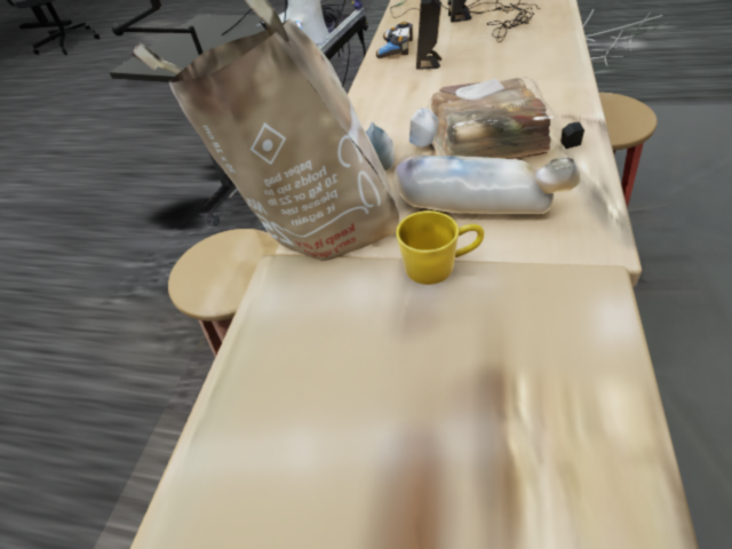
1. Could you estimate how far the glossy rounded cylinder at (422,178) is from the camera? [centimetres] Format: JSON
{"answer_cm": 84.8}
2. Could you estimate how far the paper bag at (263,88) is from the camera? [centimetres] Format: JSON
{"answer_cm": 60.0}
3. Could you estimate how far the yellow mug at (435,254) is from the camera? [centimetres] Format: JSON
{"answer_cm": 70.6}
